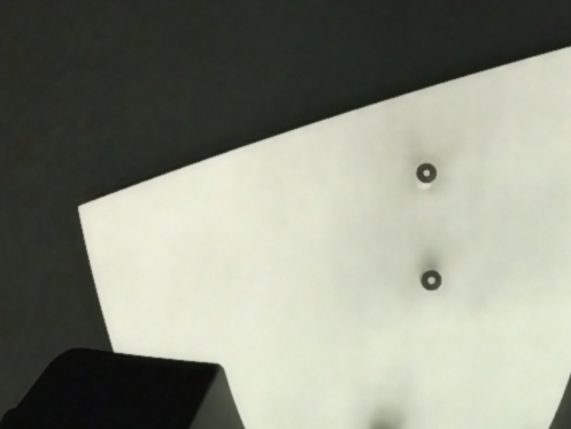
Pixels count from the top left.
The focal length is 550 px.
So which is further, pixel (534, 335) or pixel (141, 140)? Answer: pixel (141, 140)
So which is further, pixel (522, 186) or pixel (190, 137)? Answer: pixel (190, 137)
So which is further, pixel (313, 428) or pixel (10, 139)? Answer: pixel (10, 139)
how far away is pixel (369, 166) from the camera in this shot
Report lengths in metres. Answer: roughly 0.222 meters
